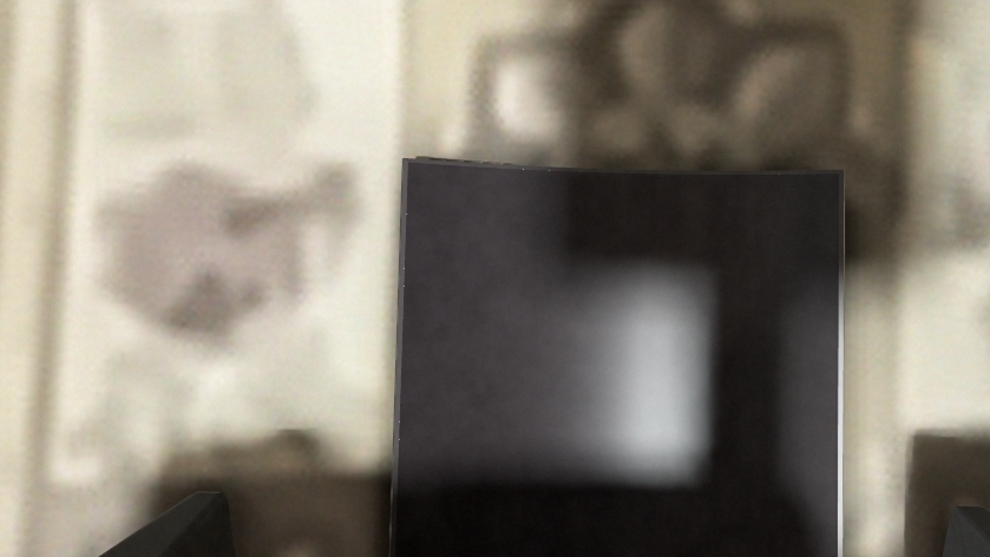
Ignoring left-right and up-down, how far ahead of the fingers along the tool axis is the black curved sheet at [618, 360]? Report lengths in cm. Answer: 2.5 centimeters ahead.
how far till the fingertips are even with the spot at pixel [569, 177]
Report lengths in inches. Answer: Approximately 1.4 inches.
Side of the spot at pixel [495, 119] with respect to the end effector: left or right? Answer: Hmm, left.
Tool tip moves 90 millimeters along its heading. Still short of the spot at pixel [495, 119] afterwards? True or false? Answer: False.
